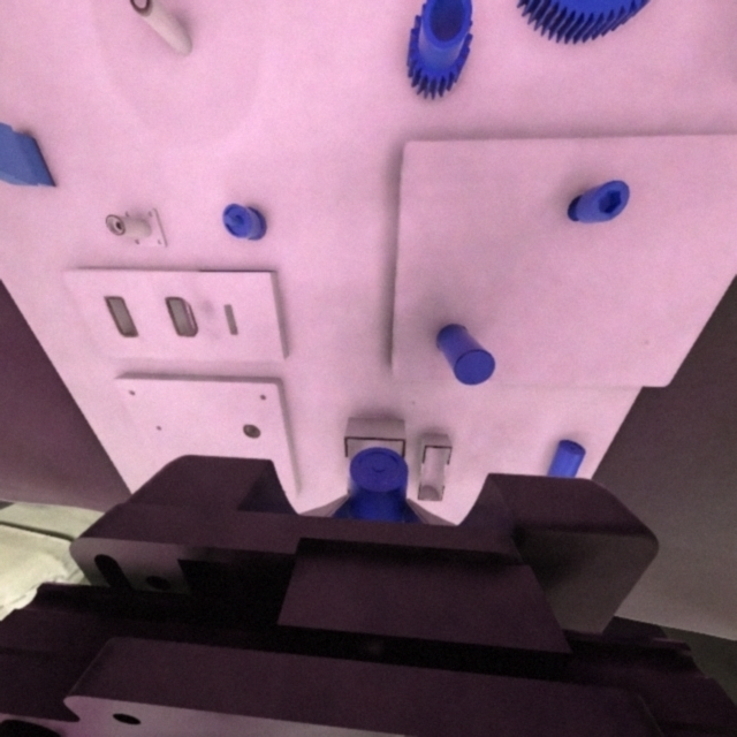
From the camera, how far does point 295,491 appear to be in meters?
0.196

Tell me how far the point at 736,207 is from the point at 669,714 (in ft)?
0.565

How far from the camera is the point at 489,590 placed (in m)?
0.028

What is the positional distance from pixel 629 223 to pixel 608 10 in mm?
69

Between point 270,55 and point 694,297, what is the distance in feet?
0.698

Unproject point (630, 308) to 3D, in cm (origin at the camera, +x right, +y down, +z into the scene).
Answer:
(12.6, -2.9, 11.7)

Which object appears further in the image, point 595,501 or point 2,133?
point 2,133

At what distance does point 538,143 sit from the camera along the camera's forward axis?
0.094 meters

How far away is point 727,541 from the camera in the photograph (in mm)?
215

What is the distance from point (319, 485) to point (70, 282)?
20.2 cm

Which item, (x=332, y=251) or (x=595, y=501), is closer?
(x=595, y=501)

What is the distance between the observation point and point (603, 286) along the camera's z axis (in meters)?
0.114

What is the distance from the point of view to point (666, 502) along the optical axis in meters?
0.199

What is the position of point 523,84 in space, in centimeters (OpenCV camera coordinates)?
(6.1, -11.2, 9.7)

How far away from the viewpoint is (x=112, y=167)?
0.383 ft

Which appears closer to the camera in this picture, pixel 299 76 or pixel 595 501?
pixel 595 501

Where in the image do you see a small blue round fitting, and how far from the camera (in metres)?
[248, 215], 0.109 metres

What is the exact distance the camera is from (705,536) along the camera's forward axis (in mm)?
213

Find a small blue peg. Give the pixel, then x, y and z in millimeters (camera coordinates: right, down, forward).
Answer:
[582, 209], at (82, -61, 93)

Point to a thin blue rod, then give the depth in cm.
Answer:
(572,458), 15.8 cm

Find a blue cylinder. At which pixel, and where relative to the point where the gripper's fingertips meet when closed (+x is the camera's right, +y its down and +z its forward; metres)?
(462, 359), offset (0.033, -0.082, -0.047)
